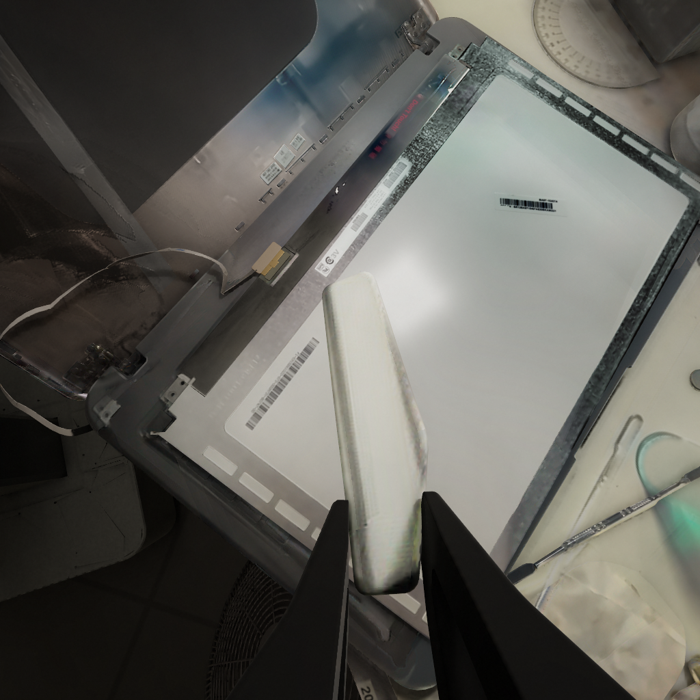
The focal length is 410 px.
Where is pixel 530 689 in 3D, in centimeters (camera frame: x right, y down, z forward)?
(1.9, 3.6, 4.3)

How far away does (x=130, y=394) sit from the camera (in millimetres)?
235

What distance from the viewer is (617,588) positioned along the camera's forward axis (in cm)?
24.7

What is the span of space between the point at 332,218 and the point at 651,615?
31.1 cm

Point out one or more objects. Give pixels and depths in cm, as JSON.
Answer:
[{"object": "display cable connector", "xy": [266, 262], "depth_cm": 25.3}, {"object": "fan", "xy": [250, 633], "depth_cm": 81.6}, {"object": "protractor", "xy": [599, 42], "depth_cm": 34.1}, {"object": "flat cable", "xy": [57, 300], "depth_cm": 22.3}, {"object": "double ended spudger", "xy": [643, 504], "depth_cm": 25.8}]

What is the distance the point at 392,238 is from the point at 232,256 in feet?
0.34

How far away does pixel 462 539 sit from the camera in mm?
71

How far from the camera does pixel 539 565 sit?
24.5 centimetres

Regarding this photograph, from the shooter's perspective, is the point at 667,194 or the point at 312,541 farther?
the point at 667,194

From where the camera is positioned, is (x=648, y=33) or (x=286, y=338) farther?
(x=648, y=33)

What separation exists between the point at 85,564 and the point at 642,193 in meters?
1.02

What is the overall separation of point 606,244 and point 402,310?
0.488ft

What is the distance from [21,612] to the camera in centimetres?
96.4

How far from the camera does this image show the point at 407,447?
94 millimetres

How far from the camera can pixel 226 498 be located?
0.23 metres

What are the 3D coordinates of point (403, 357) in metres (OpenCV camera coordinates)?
(0.033, 0.005, 0.249)

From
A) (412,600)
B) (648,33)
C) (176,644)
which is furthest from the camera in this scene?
(176,644)

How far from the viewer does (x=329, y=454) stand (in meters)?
0.23
